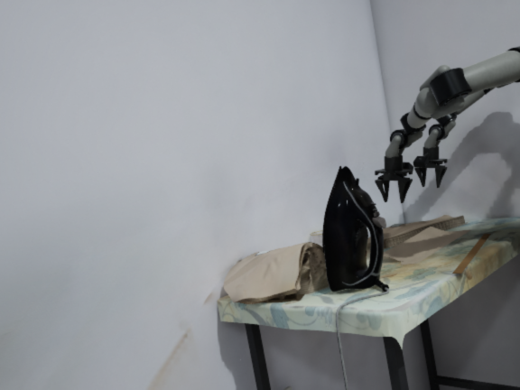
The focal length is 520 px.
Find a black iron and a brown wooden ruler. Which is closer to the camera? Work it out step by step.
Black iron: at (338, 228), depth ≈ 128.7 cm
Brown wooden ruler: at (480, 243), depth ≈ 162.6 cm
Comparison: 128.7 < 162.6
Closer to the camera: black iron
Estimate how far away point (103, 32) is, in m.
1.30
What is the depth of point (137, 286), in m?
1.32
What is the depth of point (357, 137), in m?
2.11
